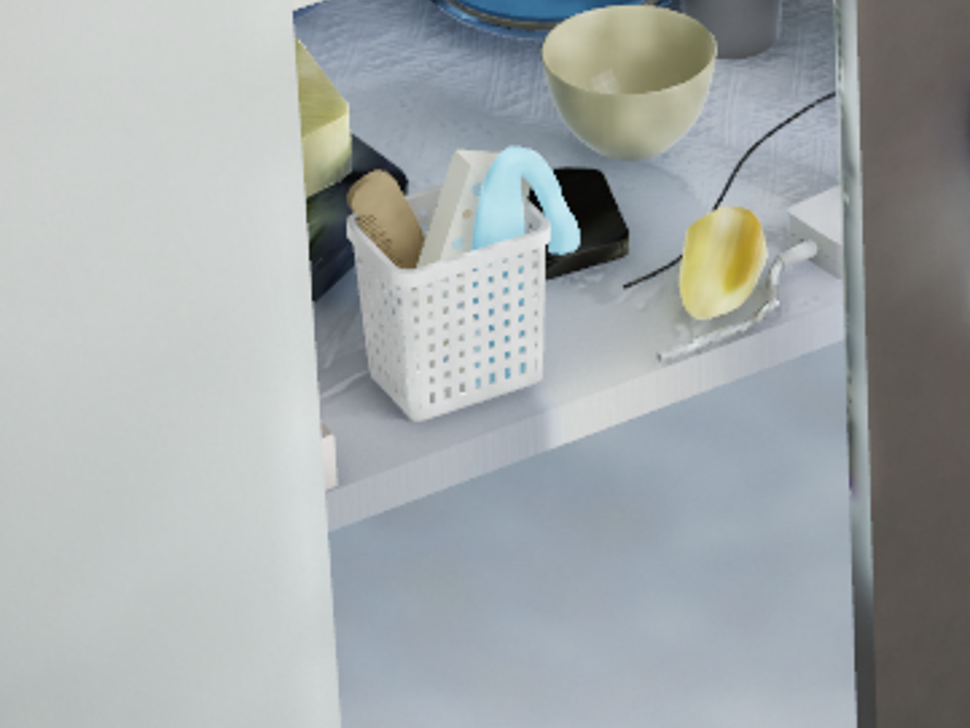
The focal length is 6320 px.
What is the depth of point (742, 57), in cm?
440.0
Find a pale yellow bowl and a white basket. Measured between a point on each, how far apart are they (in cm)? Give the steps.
Pale yellow bowl: pixel (624, 57), depth ~ 434.3 cm
White basket: pixel (423, 385), depth ~ 402.2 cm
Offset in the image plane ~ 25.6 cm
Depth offset = 434.3 - 402.2 = 32.1 cm
Total distance = sqrt(offset in the image plane**2 + depth offset**2) = sqrt(25.6**2 + 32.1**2) = 41.1 cm
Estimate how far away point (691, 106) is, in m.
4.27
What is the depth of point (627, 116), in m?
4.25
